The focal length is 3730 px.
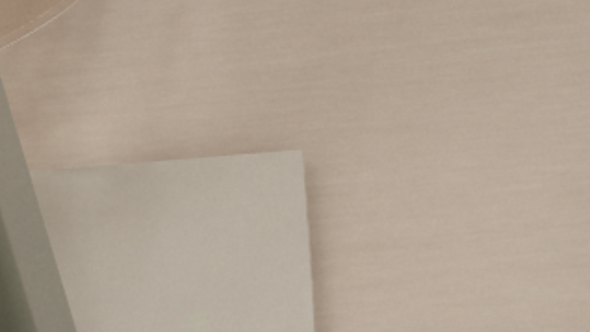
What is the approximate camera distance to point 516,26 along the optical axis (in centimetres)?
89.4

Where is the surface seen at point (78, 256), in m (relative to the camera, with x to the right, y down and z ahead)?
(-0.049, 0.021, 0.852)

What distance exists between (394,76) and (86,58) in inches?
3.16

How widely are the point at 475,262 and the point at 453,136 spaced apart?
0.150 ft

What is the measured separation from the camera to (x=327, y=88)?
2.919 ft

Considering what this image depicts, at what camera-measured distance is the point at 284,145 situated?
876 millimetres

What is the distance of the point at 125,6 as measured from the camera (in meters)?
0.931

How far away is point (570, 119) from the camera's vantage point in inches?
34.00

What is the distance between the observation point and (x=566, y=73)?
877 millimetres

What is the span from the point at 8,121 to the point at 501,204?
6.38 inches

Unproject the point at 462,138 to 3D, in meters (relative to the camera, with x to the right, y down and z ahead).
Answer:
(0.039, -0.006, 0.866)

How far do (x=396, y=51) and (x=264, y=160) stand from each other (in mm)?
50

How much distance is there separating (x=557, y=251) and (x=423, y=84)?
72 millimetres

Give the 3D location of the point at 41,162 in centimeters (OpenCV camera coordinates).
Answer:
(-6.0, -0.1, 88.8)

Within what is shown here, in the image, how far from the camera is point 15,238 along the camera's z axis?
717 millimetres

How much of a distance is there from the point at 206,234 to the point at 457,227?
5.7 cm

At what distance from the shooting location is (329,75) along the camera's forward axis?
893 millimetres

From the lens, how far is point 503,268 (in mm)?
828
